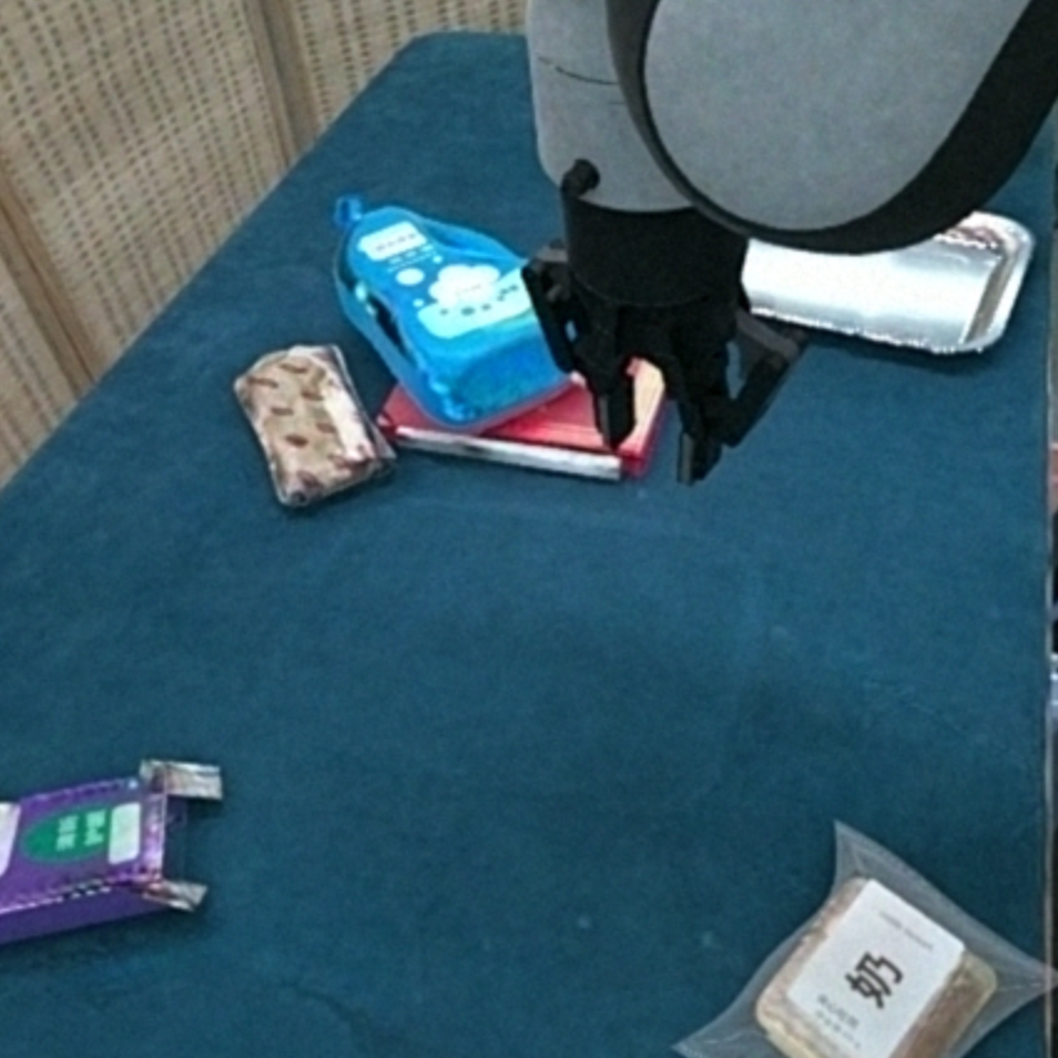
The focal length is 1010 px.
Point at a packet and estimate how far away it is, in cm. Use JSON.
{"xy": [327, 429], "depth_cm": 72.7}
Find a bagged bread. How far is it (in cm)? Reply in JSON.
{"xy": [914, 957], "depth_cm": 43.9}
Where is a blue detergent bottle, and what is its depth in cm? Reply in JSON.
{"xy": [449, 312], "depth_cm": 70.0}
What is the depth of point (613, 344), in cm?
45.0
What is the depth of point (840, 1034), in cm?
42.2
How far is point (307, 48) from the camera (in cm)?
137.6
